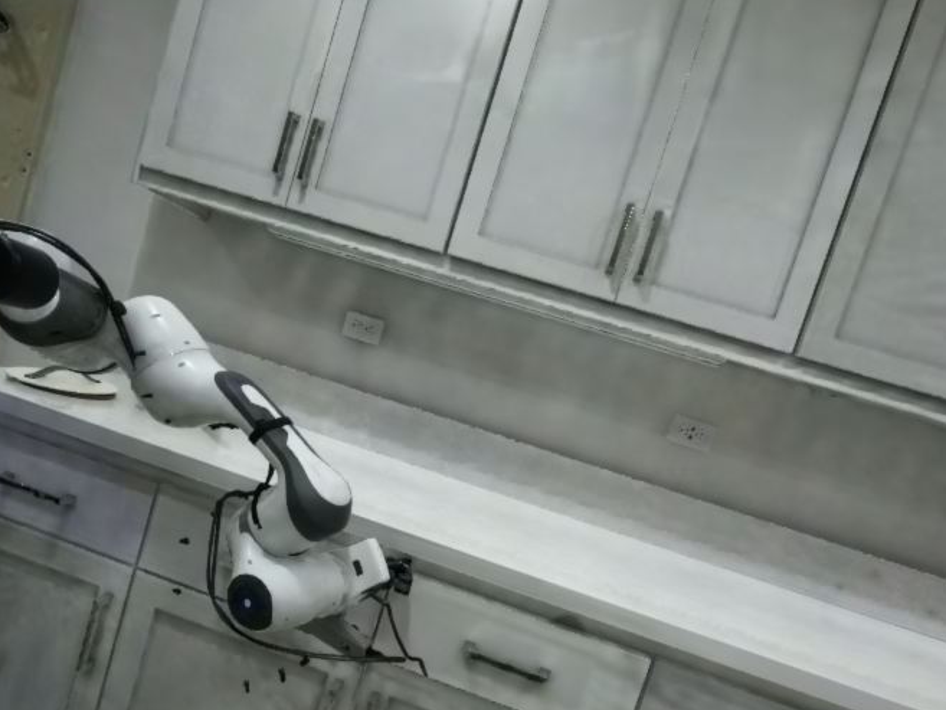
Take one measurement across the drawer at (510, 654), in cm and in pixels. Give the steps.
True span ≈ 16.5 cm
Endpoints: (494, 701), (525, 612)
Span in pixels = √((525 − 494)² + (701 − 612)²) = 94 px
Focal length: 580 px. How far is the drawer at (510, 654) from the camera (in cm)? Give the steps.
Distance from the camera = focal length × true span / span in pixels = 580 × 16.5 / 94 = 101.8 cm
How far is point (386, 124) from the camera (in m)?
1.308
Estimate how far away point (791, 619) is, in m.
1.214
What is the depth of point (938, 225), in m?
1.177
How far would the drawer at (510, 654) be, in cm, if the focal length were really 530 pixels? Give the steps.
Distance from the camera = focal length × true span / span in pixels = 530 × 16.5 / 94 = 93.0 cm
